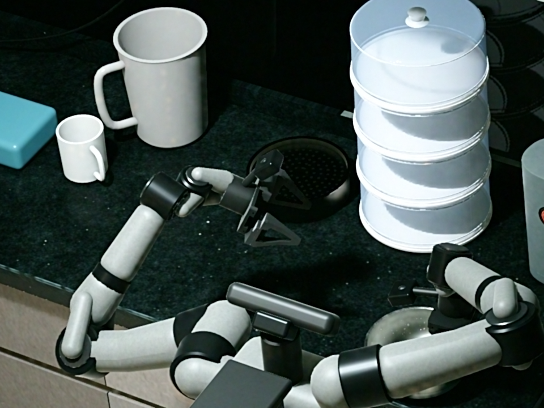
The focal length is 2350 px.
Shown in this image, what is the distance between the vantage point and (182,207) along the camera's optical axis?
3.82 metres

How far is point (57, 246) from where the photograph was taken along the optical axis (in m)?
4.29

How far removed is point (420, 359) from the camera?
3380 mm

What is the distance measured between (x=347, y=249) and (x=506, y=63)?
1.434 feet

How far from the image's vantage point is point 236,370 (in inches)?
136.53

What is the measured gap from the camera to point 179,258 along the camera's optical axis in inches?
166.67

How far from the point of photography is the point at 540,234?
13.217ft

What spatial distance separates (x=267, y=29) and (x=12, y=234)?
0.61 meters

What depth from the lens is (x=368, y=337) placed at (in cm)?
393.1

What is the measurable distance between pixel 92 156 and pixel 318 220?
44.5 centimetres

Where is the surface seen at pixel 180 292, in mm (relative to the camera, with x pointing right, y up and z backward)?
(-162, -156, -4164)

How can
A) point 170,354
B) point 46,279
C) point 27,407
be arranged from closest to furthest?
point 170,354 → point 46,279 → point 27,407

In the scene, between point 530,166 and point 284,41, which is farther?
point 284,41

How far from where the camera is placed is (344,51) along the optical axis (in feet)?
14.28

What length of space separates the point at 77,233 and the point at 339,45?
59.3 cm

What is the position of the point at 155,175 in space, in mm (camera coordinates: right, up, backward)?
(-189, 45, -3815)

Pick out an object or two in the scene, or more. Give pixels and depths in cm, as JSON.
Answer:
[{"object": "mug", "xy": [81, 144], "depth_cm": 435.2}, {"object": "white jug", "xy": [154, 38], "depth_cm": 448.2}]

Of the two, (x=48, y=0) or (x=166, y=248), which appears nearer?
(x=166, y=248)
